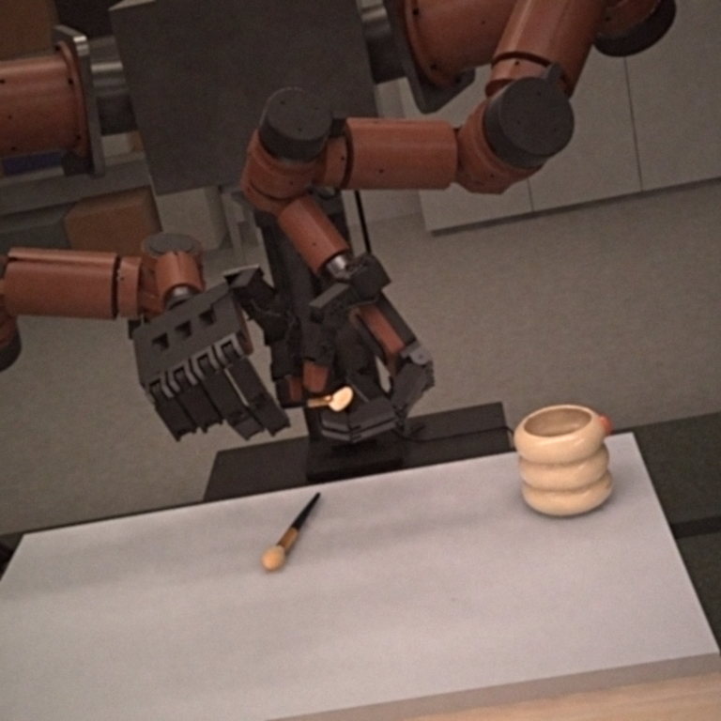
The distance from the camera to the cream ribbed container near (x=569, y=465) is 5.1 ft.
Depth-wise, of the spot at pixel (x=294, y=571) and the spot at pixel (x=599, y=675), the nearer is the spot at pixel (x=599, y=675).
The scene depth at the spot at pixel (x=374, y=323) is 5.0 ft.
The camera is separated from the spot at pixel (x=96, y=708) by 4.6 ft.
